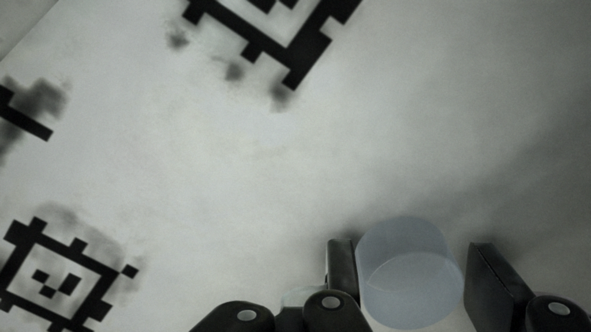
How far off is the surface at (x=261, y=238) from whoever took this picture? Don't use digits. one hundred seventy-two millimetres
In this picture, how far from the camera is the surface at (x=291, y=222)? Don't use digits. one hundred seventy millimetres
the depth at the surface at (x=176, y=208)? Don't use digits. one hundred sixty-six millimetres
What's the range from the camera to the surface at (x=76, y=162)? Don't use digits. one hundred fifty-eight millimetres
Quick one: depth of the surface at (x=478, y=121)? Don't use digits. one hundred fifty-seven millimetres
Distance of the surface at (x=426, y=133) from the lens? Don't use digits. one hundred fifty-eight millimetres
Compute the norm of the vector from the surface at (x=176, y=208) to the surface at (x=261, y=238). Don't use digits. twenty-seven millimetres
